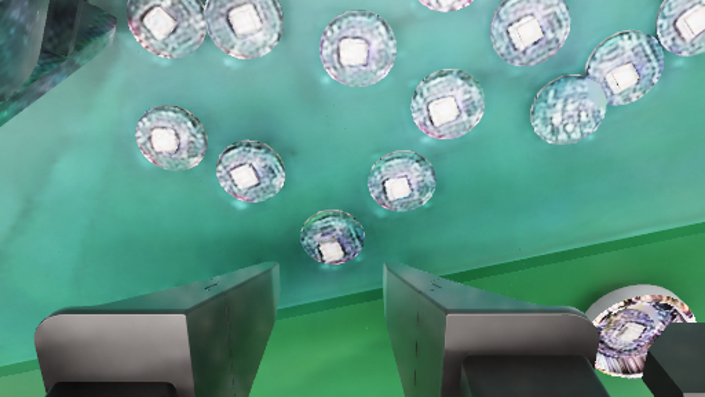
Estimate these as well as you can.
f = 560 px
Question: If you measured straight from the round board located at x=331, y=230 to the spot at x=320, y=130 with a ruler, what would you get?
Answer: Estimated: 0.035 meters.

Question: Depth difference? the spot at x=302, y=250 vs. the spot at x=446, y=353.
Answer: The spot at x=302, y=250 sits 0.087 meters further back.

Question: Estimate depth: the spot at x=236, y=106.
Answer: Estimated at 0.166 meters.

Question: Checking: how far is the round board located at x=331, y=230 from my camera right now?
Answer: 0.185 meters or so.

